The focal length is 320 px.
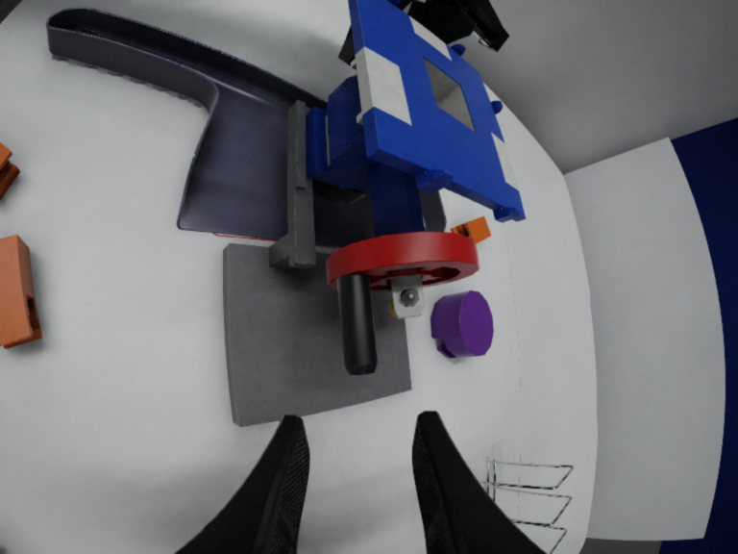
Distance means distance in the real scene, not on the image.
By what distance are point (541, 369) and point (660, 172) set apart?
30.38 inches

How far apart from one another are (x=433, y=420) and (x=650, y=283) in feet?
3.130

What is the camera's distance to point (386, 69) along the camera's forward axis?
104mm

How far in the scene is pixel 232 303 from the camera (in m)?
0.158

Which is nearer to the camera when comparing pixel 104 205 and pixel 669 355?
pixel 104 205

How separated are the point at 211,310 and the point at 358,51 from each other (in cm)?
14.5

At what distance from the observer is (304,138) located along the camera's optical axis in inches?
6.54

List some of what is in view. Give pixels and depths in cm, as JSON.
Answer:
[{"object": "handwheel", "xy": [358, 340], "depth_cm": 12.3}, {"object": "cap", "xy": [473, 334], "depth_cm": 26.4}, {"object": "dark grey tray", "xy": [240, 92], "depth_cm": 19.3}, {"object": "blue mechanical apparatus", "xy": [387, 147], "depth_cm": 9.2}]

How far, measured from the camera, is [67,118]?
0.375 ft

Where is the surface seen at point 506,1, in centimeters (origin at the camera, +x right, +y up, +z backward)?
(23.3, 46.5, -37.1)

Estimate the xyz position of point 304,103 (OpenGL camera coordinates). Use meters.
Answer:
(-0.039, 0.103, -0.171)

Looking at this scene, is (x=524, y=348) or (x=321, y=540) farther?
(x=524, y=348)

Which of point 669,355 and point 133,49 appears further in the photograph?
point 669,355

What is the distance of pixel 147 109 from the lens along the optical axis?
0.495ft

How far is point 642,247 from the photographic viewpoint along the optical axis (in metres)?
0.689

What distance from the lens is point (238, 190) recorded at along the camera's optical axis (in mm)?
184

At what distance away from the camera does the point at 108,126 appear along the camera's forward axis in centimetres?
13.3

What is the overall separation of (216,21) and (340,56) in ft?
0.430
